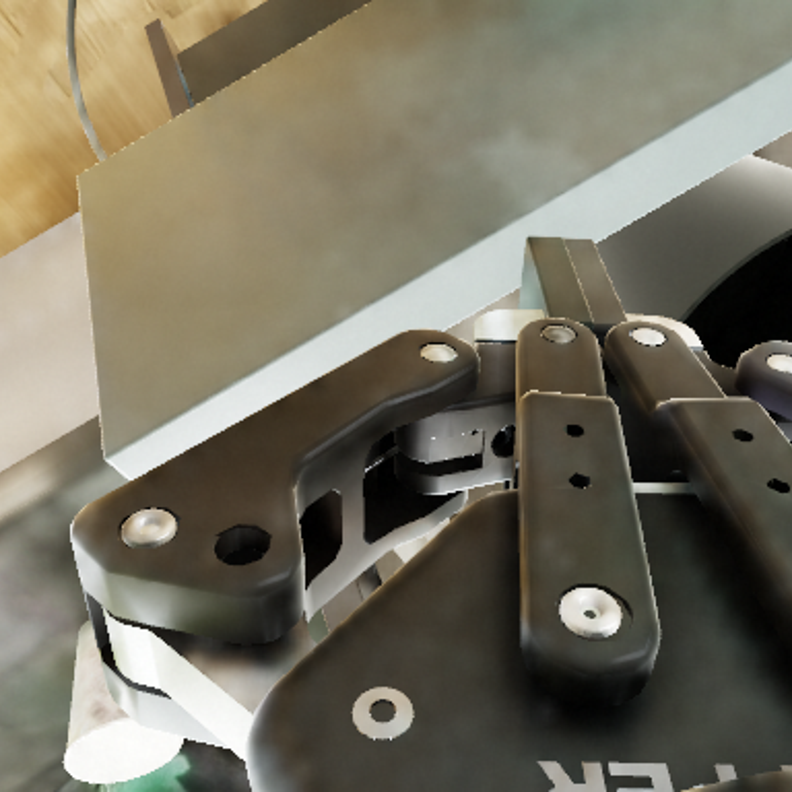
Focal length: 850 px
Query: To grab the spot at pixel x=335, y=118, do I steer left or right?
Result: Left.
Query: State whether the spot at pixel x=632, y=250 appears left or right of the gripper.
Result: Right.
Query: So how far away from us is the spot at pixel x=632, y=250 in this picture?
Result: 12.7 in.
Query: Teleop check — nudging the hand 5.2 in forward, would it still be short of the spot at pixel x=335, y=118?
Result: No.
